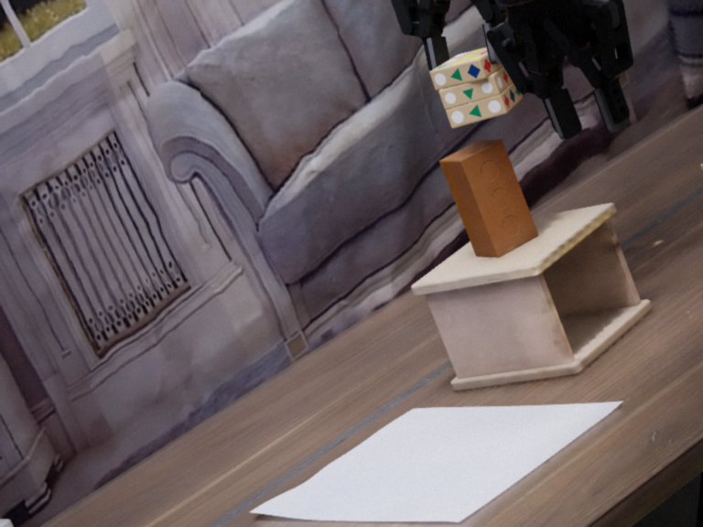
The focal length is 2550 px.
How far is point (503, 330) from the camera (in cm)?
235.4
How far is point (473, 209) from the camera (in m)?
2.363
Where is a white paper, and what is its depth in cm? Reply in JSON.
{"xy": [430, 457], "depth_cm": 225.2}
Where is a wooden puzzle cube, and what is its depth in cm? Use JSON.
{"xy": [470, 102], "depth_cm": 232.5}
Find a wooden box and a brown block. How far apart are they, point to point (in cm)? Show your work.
Wooden box: pixel (501, 311), depth ≈ 234.6 cm
Brown block: pixel (493, 228), depth ≈ 236.1 cm
Offset in the image plane ≈ 7.7 cm
Depth offset = 236.1 - 234.6 = 1.5 cm
Distance = √(offset in the image plane² + depth offset²) = √(7.7² + 1.5²) = 7.8 cm
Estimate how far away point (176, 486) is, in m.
2.468
